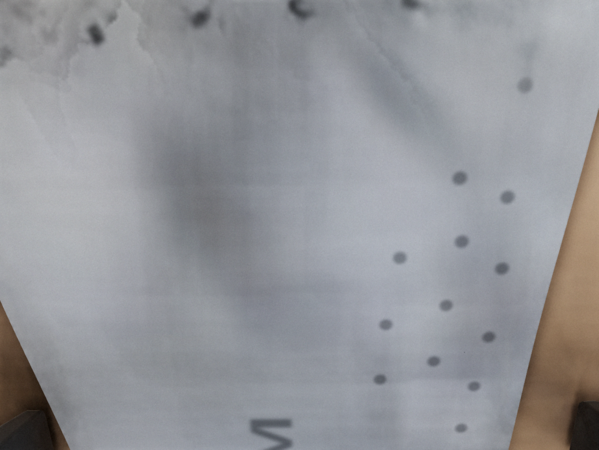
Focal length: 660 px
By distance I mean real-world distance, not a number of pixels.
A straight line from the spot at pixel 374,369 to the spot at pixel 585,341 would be 37 mm long.
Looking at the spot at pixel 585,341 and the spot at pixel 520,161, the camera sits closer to the spot at pixel 520,161.
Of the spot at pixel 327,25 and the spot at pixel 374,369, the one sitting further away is the spot at pixel 374,369.
